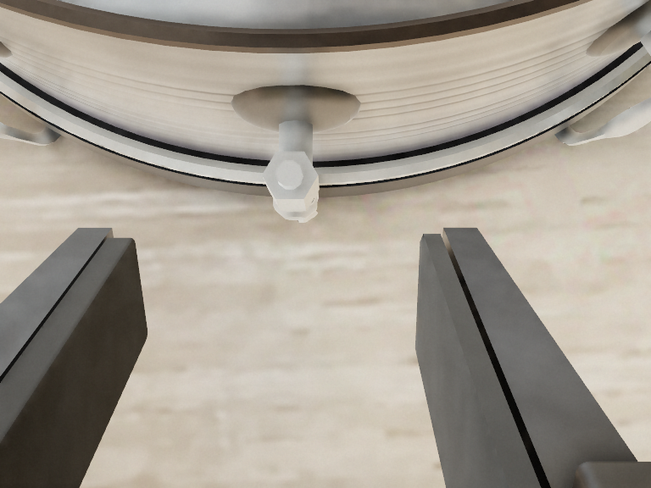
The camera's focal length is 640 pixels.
distance left right from fingers to the surface at <564, 346>?
(A) 7.1 cm left
(B) 7.1 cm right
(B)
how much distance between gripper fingers and the surface at <169, 270>
(A) 16.2 cm
(B) 10.7 cm
(B)
Robot self-check: advance 18 cm in gripper direction; still short of the surface at <564, 346>?
(A) No
(B) Yes
(A)
What's the camera's distance to the surface at <257, 261>?
(A) 37.5 cm
(B) 26.0 cm
(C) 18.0 cm
(D) 54.2 cm
(C)
In this wrist-cam shot, is the surface at <257, 261> on the left or the right side of the fingers?
(A) right
(B) left
(B)
